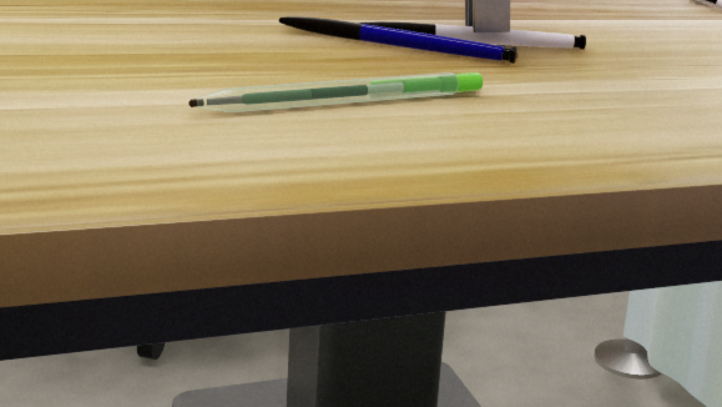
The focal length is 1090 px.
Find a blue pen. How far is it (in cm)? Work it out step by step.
Position in the image: (339, 25)
Edge pixels: (279, 19), (518, 56)
Size in the image = √((518 - 279)² + (56 - 19)²) = 242 px
Physical size ≈ 14.3 cm
Depth = focal length · physical size / size in the image = 1090 · 14.3 / 242 = 64.4 cm
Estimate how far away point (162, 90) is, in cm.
50.0
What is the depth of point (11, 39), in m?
0.566
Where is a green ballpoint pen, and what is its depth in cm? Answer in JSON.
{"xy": [442, 81], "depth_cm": 52.4}
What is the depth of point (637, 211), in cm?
42.7
